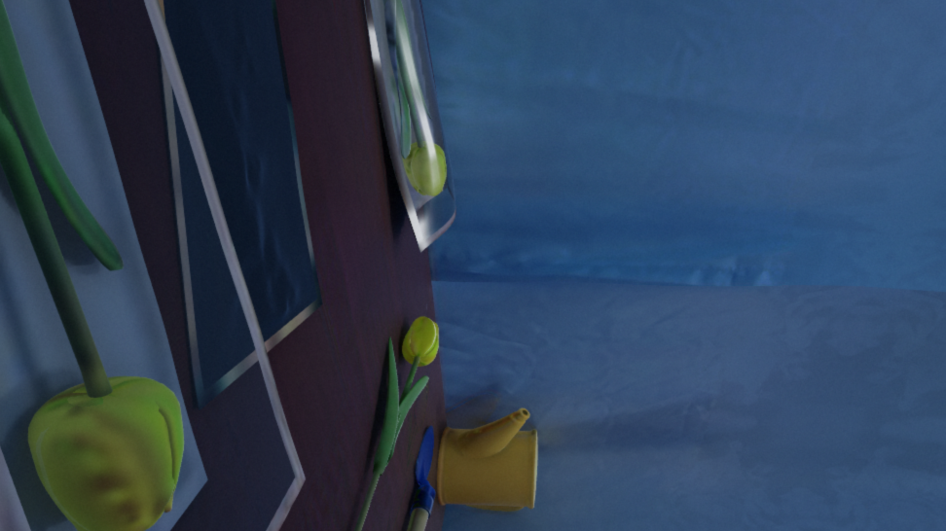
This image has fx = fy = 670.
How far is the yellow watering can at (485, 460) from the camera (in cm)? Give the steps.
Real size ≈ 11.9 cm
Edges: (437, 460), (536, 460)
Size in pixels = 536 - 437 = 99 px
Depth = focal length * real size / size in pixels = 670 * 11.9 / 99 = 80.5 cm
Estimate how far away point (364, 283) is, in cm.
46.3
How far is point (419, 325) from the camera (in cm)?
58.7
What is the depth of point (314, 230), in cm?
36.3
